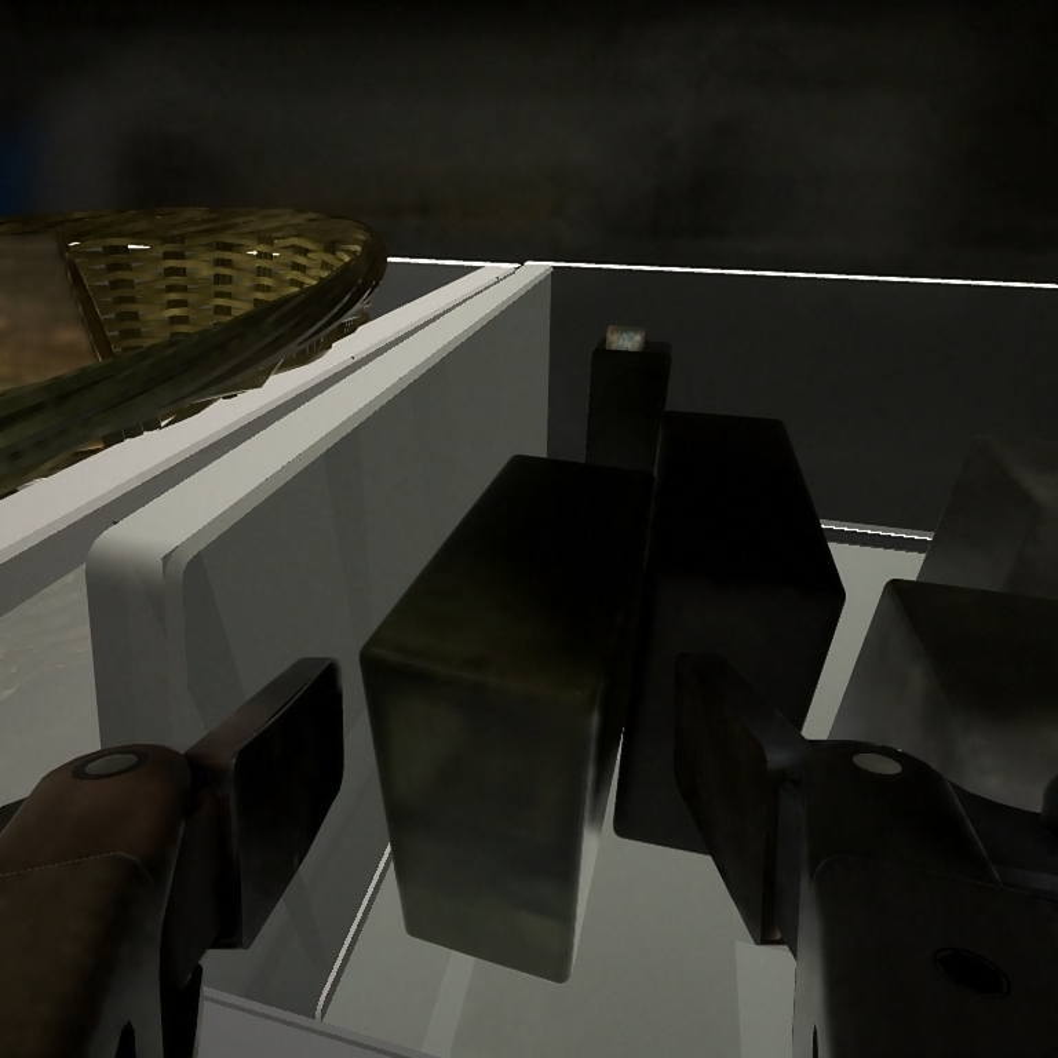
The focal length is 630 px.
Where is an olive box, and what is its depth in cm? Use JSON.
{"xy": [464, 762], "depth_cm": 11.4}
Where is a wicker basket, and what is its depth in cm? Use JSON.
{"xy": [305, 318], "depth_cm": 13.1}
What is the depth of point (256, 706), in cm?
7.8
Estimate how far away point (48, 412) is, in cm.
8.8
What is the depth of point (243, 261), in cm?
24.8
